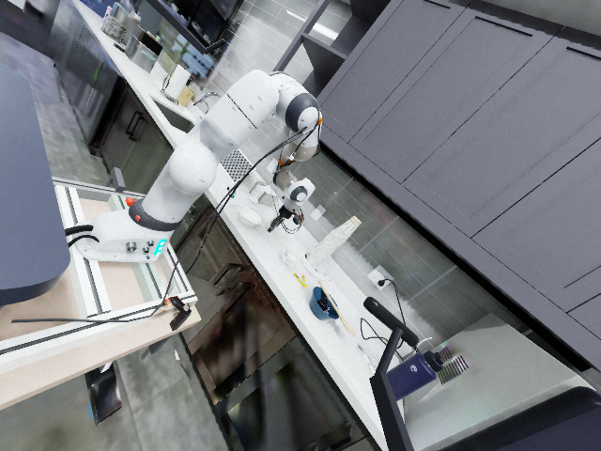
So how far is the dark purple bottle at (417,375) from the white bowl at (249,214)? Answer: 1068 mm
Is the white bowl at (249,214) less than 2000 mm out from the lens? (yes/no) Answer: Yes
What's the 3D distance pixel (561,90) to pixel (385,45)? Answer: 763 mm
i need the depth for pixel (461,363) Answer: 788 mm
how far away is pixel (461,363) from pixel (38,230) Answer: 1298 mm
